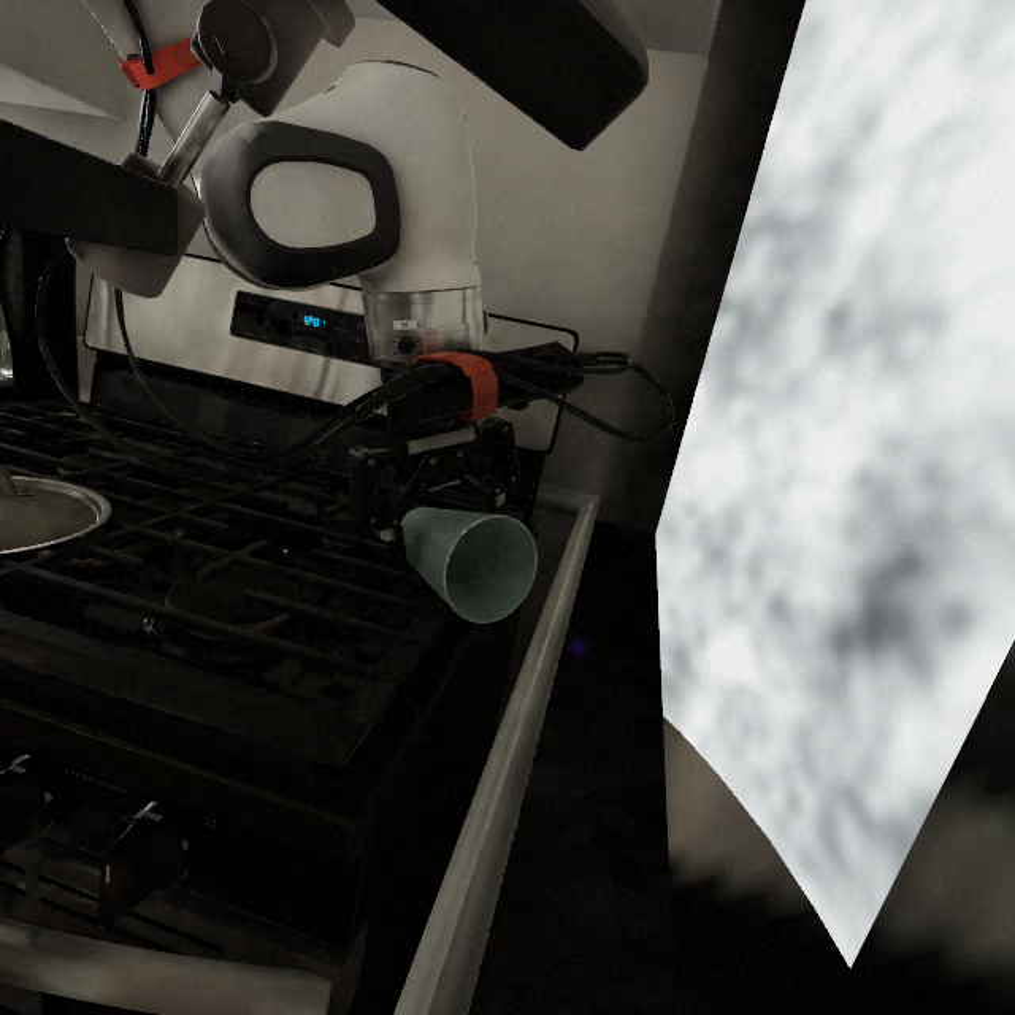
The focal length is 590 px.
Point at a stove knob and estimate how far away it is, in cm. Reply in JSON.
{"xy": [135, 866], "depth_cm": 32.9}
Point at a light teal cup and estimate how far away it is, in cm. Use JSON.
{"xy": [486, 587], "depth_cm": 52.0}
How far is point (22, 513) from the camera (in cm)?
48.0
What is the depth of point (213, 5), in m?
0.130
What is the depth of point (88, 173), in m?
0.132
